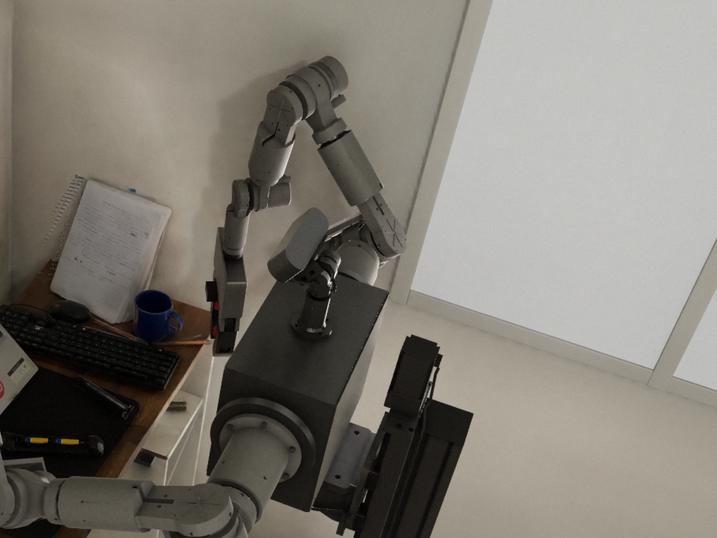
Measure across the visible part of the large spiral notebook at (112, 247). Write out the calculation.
Physical size: about 29.8 cm
Edge pixels: (90, 310), (133, 189)
Apparent size = sqrt((133 - 90)^2 + (310 - 189)^2) = 128 px
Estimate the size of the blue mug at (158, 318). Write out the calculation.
Physical size: about 11.5 cm
Edge pixels: (158, 290), (158, 341)
Apparent size = 341 - 290 = 51 px
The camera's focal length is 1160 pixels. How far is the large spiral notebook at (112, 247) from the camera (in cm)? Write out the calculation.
Distance = focal length * physical size / apparent size = 1160 * 29.8 / 128 = 270.1 cm
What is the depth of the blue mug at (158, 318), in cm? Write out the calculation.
Distance = focal length * physical size / apparent size = 1160 * 11.5 / 51 = 261.6 cm
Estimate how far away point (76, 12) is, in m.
2.40
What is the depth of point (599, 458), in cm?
260.9
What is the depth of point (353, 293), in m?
1.94
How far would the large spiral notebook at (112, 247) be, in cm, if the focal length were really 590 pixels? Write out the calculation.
Distance = focal length * physical size / apparent size = 590 * 29.8 / 128 = 137.4 cm
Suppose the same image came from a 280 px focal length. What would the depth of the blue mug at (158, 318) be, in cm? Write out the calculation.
Distance = focal length * physical size / apparent size = 280 * 11.5 / 51 = 63.1 cm
